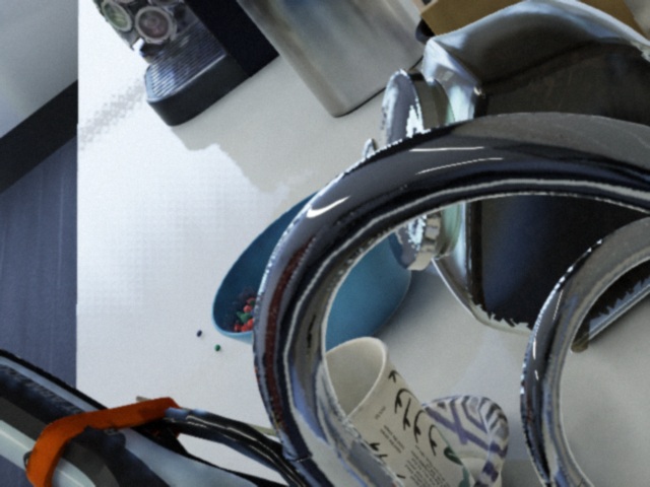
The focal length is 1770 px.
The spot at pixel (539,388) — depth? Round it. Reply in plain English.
74 cm.
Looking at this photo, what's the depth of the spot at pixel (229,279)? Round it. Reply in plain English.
Approximately 143 cm.
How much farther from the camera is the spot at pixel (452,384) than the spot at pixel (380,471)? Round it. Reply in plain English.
by 56 cm
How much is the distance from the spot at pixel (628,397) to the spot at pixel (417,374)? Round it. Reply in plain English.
approx 22 cm
